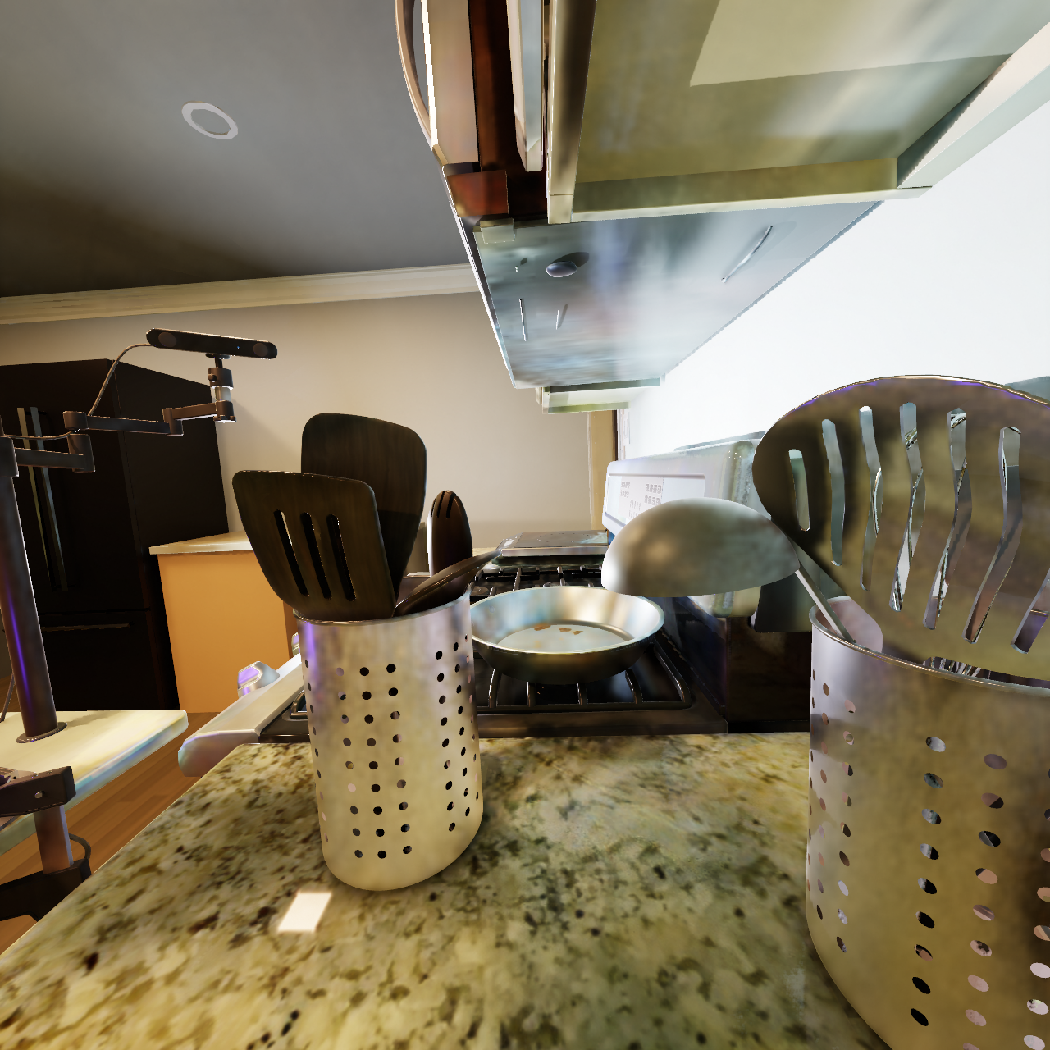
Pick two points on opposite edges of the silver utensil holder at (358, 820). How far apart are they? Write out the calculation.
True size ≈ 12.4 cm
Opposite edges: (311, 751), (478, 731)
Size in pixels = √((478 - 311)² + (751 - 731)²) = 168 px
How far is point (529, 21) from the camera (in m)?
0.231
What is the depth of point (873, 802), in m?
0.184
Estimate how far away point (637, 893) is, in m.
0.265
